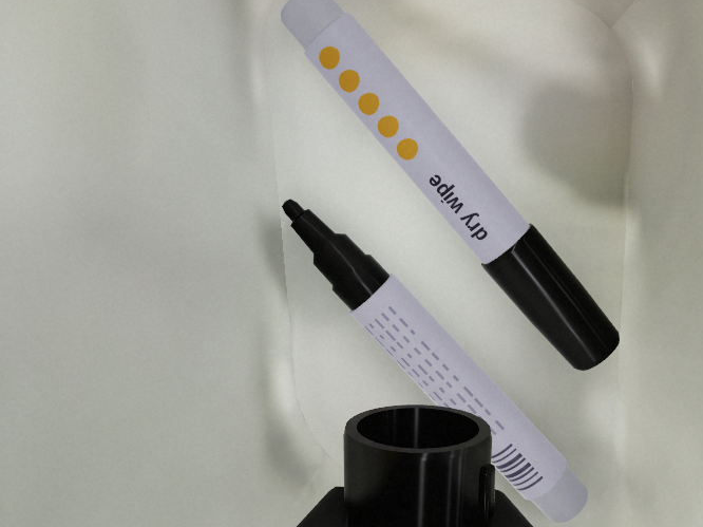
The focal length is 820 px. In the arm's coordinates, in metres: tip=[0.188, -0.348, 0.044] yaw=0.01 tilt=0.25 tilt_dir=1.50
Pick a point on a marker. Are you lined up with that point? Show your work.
Marker: pixel (432, 352)
Where the gripper would land: (409, 336)
Gap right in the picture ≈ 0.006 m
Gap up in the picture ≈ -0.004 m
Picture right, in the arm's axes = (cos(yaw), sin(yaw)) = (cos(0.01), sin(0.01)) = (1.000, 0.010)
Picture up, in the arm's axes = (-sin(yaw), cos(yaw)) = (-0.010, 1.000)
Move = gap right × picture right + gap up × picture up = 0.006 × (1.000, 0.010) + (-0.004) × (-0.010, 1.000) = (0.006, -0.004) m
Target = tip + move = (0.188, -0.348) + (0.006, -0.004) = (0.194, -0.352) m
Length of the move = √(0.006² + (-0.004)²) = 0.007 m
Lined up (within 0.02 m)? 0.007 < 0.02, so yes
